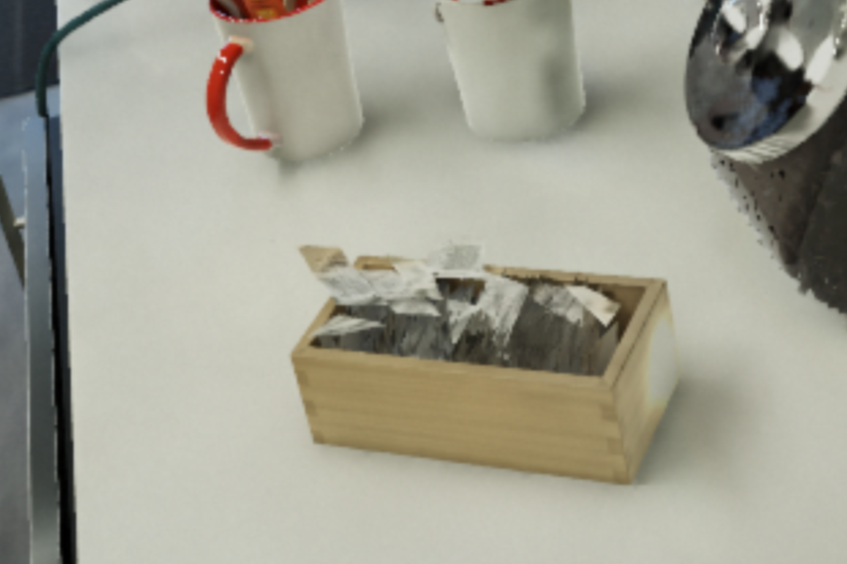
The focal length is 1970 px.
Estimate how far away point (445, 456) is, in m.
1.009
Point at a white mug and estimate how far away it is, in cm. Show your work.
Location: (532, 102)
Opposite edges: (449, 54), (577, 36)
Size in pixels = √((577 − 449)² + (54 − 36)²) = 129 px
True size ≈ 8.2 cm
Distance = focal length × true size ÷ size in pixels = 1970 × 8.2 ÷ 129 = 125.2 cm
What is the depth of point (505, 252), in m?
1.168
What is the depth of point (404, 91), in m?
1.373
